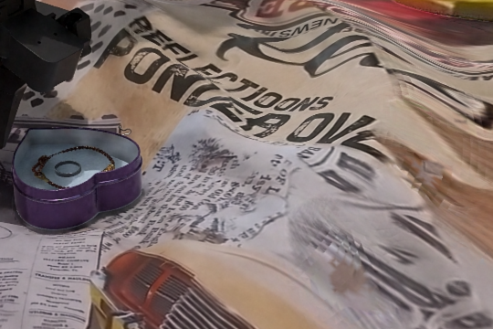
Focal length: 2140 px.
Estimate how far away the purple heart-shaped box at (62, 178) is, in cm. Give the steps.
Actual size ≈ 10.3 cm
Endpoints: (12, 178), (141, 178)
Size in the image = 141 - 12 = 129 px
Depth = focal length × actual size / size in the image = 2140 × 10.3 / 129 = 170.9 cm
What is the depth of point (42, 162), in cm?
171.3
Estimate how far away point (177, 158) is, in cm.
172.8
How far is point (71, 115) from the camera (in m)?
1.80
